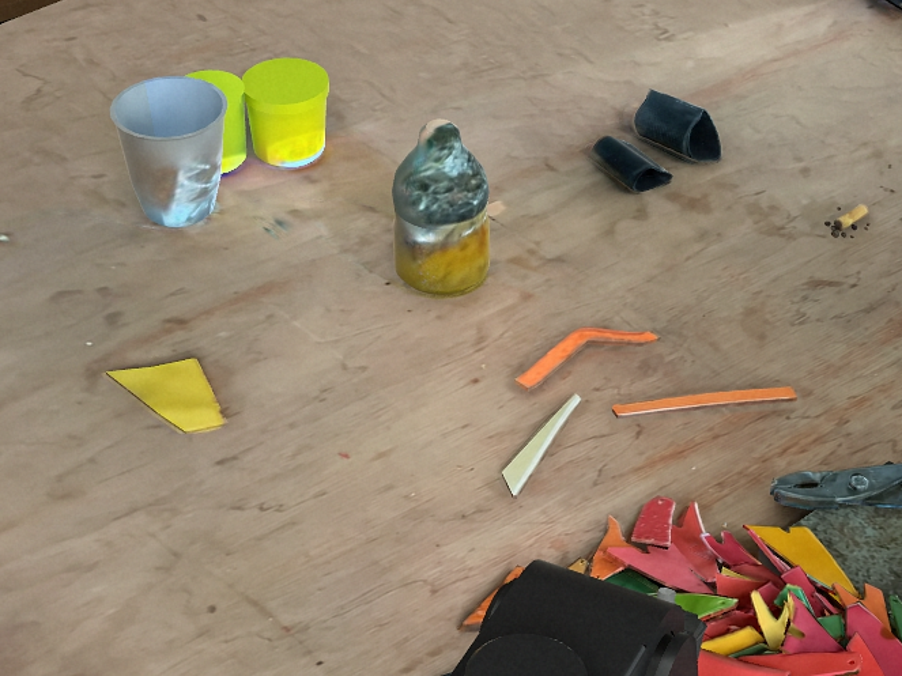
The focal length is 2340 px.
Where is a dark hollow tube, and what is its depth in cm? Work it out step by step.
Position in the image: (655, 120)
Edge pixels: (639, 107), (720, 143)
Apparent size = √((720 − 639)² + (143 − 107)²) = 89 px
True size ≈ 6.1 cm
Depth = focal length × true size ÷ apparent size = 2340 × 6.1 ÷ 89 = 160.4 cm
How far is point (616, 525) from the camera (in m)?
1.286
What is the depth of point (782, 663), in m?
1.134
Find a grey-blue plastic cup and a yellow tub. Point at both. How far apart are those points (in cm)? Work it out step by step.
Grey-blue plastic cup: at (151, 136), depth ≈ 145.0 cm
Yellow tub: at (274, 99), depth ≈ 153.1 cm
Difference across the image ≈ 7.3 cm
Depth difference = 153.1 − 145.0 = 8.1 cm
Straight-line distance = √(difference across the image² + depth difference²) = √(7.3² + 8.1²) = 10.9 cm
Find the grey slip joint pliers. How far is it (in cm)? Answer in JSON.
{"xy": [811, 487], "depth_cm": 128.6}
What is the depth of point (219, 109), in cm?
149.2
